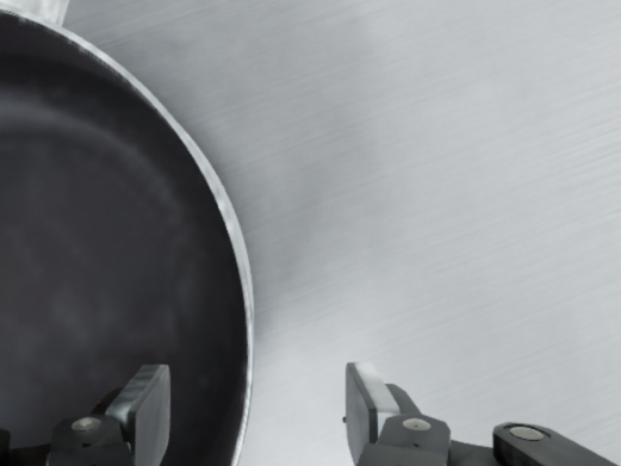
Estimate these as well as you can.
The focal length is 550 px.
Check whether the distance from the camera to pixel x=146, y=423 exceeds 20 centimetres. Reply YES or NO. NO
Need depth of pixel x=618, y=94 from the camera. Answer in cm. A rough figure will do. Say it as you would aloud. Thirty centimetres
How far does pixel x=542, y=432 sit from pixel x=122, y=367? Answer in cm. A rough figure will do. Say it as you would aloud. Twenty-two centimetres
How far is pixel x=404, y=262 away from pixel x=618, y=94? Answer in cm. A rough figure will do. Say it as you would aloud. Fourteen centimetres
Pixel x=122, y=367 is how far from the camera? Answer in cm. A rough figure will do. Say it as you would aloud. Twenty-eight centimetres
Tell me by how much pixel x=482, y=324 is farther from the camera than pixel x=542, y=432. Answer in cm. A rough figure will do. Say it as you would aloud. Nineteen centimetres
Estimate the distance that separates pixel x=604, y=155 and pixel x=482, y=324. Answer in cm. A rough figure will do. Say it as you would aloud. Eleven centimetres
What's the z-distance of pixel x=604, y=155 from the camera? Answer in cm. A rough figure will do. Say it as you would aloud. Thirty centimetres
